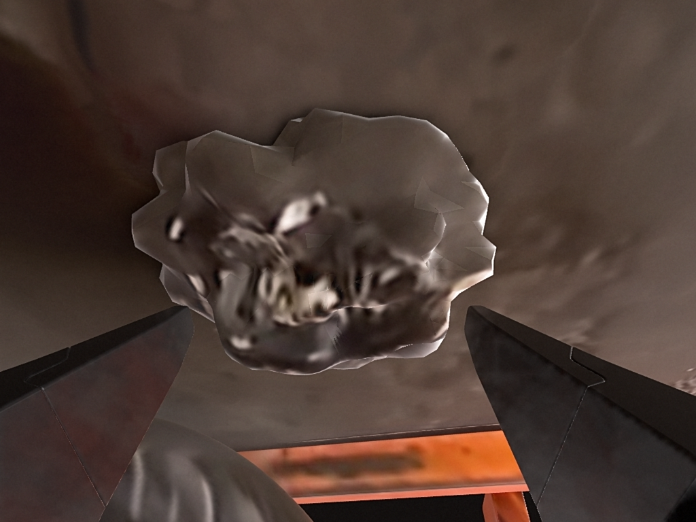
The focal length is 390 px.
Between the dark metal scrap at (333, 211) and point (234, 1), the distance is 5 centimetres.
Point (480, 323) is at a depth of 11 centimetres.
Of the pair point (493, 173) and point (508, 272), the one farther out is point (508, 272).
